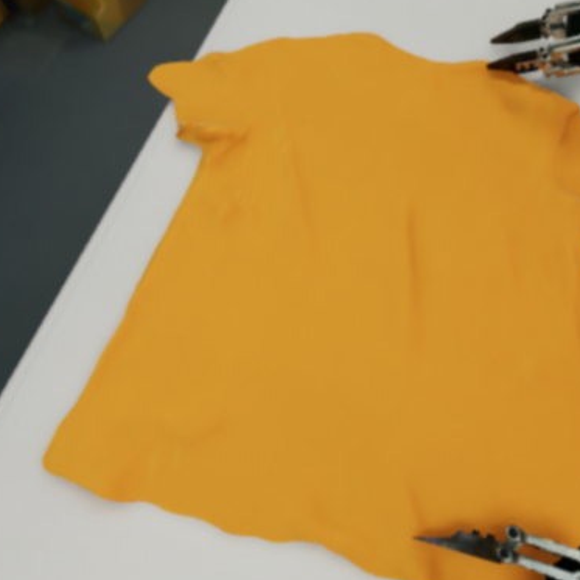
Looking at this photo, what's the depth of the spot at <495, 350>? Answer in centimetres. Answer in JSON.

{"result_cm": 43.1}

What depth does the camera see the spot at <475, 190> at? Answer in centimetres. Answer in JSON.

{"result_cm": 49.4}

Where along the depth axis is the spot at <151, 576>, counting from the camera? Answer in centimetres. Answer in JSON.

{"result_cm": 38.2}

